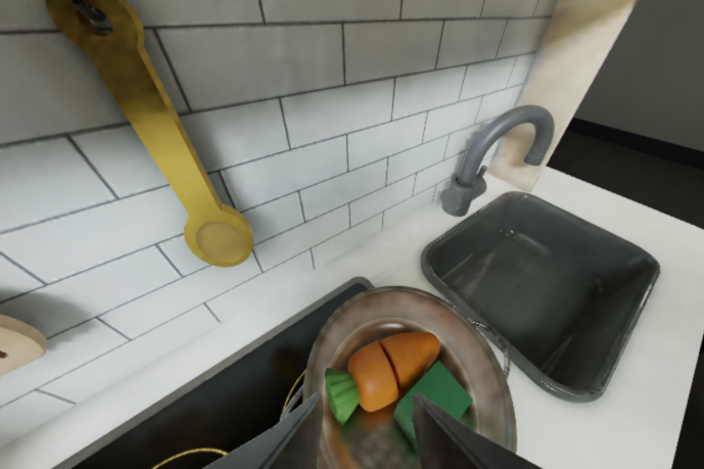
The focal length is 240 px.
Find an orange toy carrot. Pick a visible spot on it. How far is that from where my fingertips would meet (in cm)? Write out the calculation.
Where the fingertips would meet: pixel (367, 401), depth ≈ 9.5 cm
Orange toy carrot: pixel (369, 373), depth ≈ 15.7 cm
Ahead = object depth − fingertip depth = 15.7 − 9.5 = 6.2 cm
Right of the fingertips ≈ 0.2 cm
Down from the fingertips ≈ 3.4 cm
Total distance = √(ahead² + right² + down²) = √(6.2² + 0.2² + 3.4²) = 7.1 cm
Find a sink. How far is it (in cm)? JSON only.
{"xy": [585, 287], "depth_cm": 31.9}
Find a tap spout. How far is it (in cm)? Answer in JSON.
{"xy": [510, 122], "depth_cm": 26.6}
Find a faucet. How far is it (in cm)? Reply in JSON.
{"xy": [458, 201], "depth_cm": 31.3}
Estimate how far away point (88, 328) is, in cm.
15.6
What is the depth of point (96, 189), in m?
0.12
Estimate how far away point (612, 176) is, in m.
1.42
